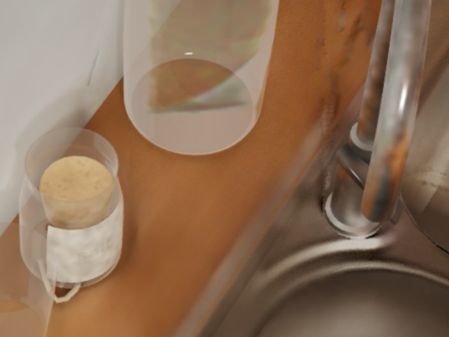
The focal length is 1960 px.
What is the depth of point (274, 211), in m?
1.73
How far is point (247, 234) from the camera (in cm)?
171.8
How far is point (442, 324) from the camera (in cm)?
174.6
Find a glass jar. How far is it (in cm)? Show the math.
Position in the image: (89, 226)
Edge pixels: (67, 127), (75, 294)
Apparent size = √((75 − 67)² + (294 − 127)²) = 167 px
Real size ≈ 14.6 cm
Distance from the camera = focal length × real size / apparent size = 1960 × 14.6 / 167 = 171.4 cm
